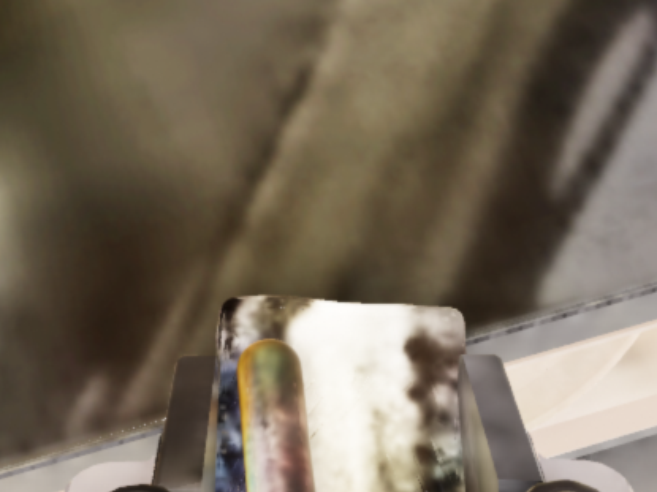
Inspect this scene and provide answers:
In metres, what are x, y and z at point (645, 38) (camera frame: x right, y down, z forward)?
(0.069, -0.045, 0.253)

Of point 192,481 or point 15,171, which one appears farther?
point 15,171

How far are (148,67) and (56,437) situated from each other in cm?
8.2

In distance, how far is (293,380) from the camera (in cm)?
18.5

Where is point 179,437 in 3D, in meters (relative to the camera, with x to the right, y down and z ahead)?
(-0.021, 0.028, 0.164)

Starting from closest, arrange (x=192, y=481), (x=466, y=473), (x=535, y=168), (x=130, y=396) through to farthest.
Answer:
(x=192, y=481) < (x=466, y=473) < (x=130, y=396) < (x=535, y=168)

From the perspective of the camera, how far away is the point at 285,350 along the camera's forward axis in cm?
18.7

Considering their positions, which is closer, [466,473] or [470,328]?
[466,473]

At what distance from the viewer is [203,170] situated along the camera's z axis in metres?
0.238

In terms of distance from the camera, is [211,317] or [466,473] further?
[211,317]

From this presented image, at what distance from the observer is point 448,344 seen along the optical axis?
0.646ft

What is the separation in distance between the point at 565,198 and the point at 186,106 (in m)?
0.082

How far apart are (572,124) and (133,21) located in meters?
0.097

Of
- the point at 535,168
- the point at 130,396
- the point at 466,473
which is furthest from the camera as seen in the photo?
the point at 535,168

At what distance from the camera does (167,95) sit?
9.58 inches

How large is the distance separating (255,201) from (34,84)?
5.5 cm

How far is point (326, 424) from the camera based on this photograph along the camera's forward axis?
7.44 inches

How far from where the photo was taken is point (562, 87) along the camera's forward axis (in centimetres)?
24.8

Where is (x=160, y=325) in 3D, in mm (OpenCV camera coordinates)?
(-33, 16, 225)

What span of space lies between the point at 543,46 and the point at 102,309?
4.35 inches

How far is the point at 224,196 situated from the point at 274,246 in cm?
1.5

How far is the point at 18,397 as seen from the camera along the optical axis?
0.719 ft

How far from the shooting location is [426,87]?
0.246 m
